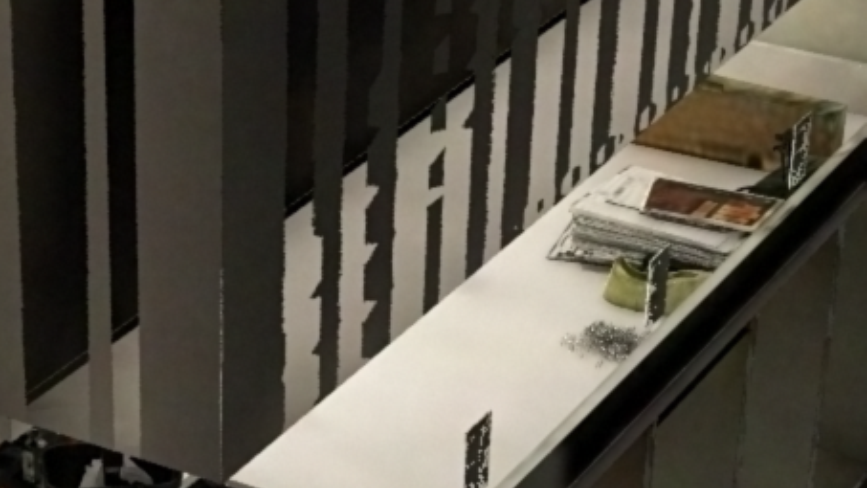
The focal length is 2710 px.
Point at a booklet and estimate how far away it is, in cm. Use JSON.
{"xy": [663, 190], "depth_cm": 460.0}
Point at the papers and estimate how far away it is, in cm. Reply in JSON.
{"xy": [596, 205], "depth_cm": 458.1}
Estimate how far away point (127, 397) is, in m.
3.146
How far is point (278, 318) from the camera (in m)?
2.987
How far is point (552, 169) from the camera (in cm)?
372.1
